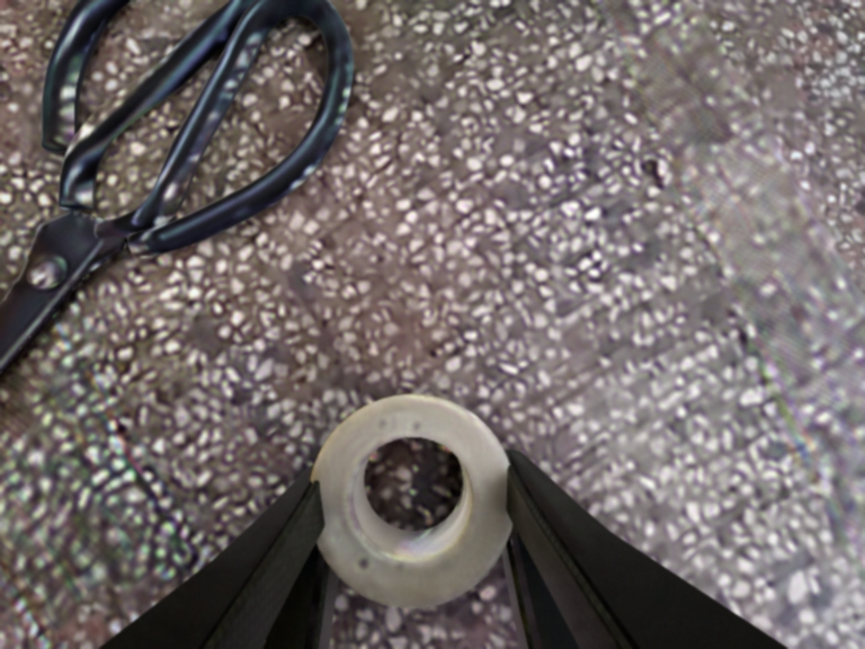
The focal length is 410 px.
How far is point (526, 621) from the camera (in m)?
0.074
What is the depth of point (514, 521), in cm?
7.8
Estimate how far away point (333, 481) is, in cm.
8.3
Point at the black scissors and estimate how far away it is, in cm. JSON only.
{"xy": [54, 272], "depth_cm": 10.0}
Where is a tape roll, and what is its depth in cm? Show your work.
Position in the image: (380, 557)
Edges: (407, 394), (415, 608)
Size in the image = √((415 - 407)² + (608 - 394)²) = 214 px
Actual size ≈ 4.1 cm
Depth = focal length · actual size / size in the image = 410 · 4.1 / 214 = 7.9 cm
